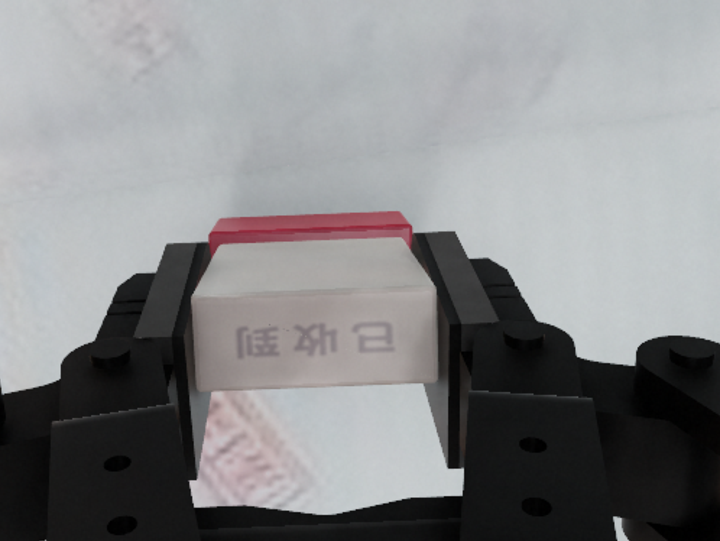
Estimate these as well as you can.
Of the spot at column 596, row 116 and the spot at column 671, row 465, the one nearer the lens is the spot at column 671, row 465.
In camera coordinates, the spot at column 486, row 206 has a depth of twenty centimetres.
From where the picture was taken, the spot at column 292, row 198 is about twenty centimetres away.
The 3D distance between the spot at column 486, row 206 and the spot at column 83, row 128 comes to nine centimetres.
From the viewpoint of this photo, the spot at column 83, row 128 is nineteen centimetres away.
